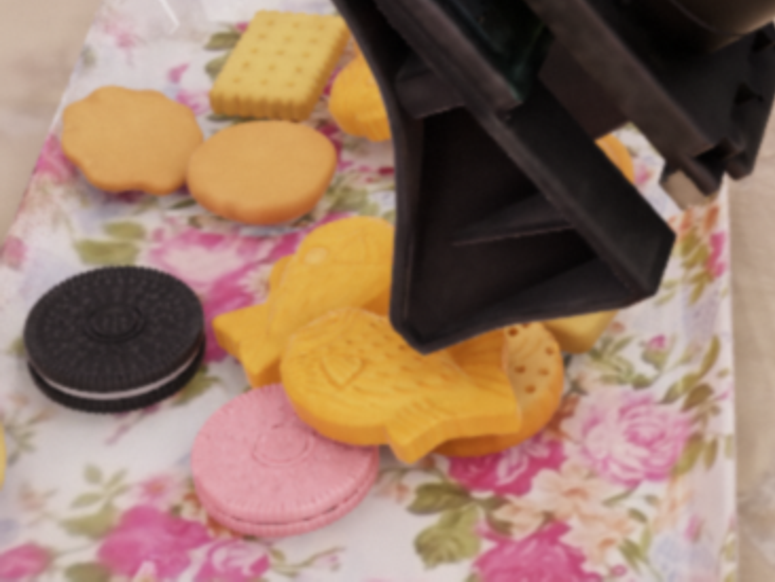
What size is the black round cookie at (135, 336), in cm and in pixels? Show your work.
Actual size ≈ 4.5 cm
Endpoints: (25, 351), (205, 328)
Size in the image = √((205 - 25)² + (351 - 328)²) = 181 px
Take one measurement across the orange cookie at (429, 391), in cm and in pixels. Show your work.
Actual size ≈ 6.2 cm
Endpoints: (279, 371), (518, 404)
Size in the image = √((518 - 279)² + (404 - 371)²) = 241 px
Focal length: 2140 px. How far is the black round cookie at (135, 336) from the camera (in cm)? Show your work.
Distance from the camera = focal length · actual size / size in the image = 2140 · 4.5 / 181 = 53.2 cm
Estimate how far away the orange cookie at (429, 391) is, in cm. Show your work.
Distance from the camera = focal length · actual size / size in the image = 2140 · 6.2 / 241 = 55.1 cm
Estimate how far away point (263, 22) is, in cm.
68.6
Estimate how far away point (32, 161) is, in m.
0.646
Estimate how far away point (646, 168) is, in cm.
63.6
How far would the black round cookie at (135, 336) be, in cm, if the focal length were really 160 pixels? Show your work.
Distance from the camera = focal length · actual size / size in the image = 160 · 4.5 / 181 = 4.0 cm
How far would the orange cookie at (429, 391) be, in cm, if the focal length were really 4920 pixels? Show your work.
Distance from the camera = focal length · actual size / size in the image = 4920 · 6.2 / 241 = 126.6 cm
